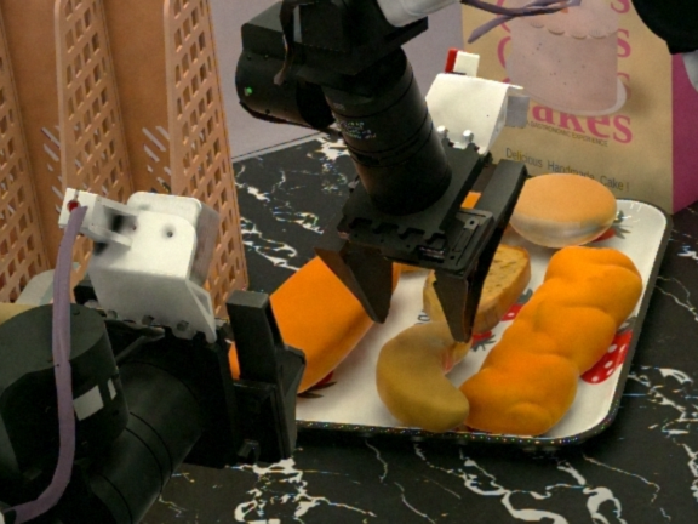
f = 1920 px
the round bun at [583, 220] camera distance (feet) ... 4.8
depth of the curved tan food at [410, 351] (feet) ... 4.3
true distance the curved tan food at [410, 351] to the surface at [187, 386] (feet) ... 1.2
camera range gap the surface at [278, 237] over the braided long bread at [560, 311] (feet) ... 0.8
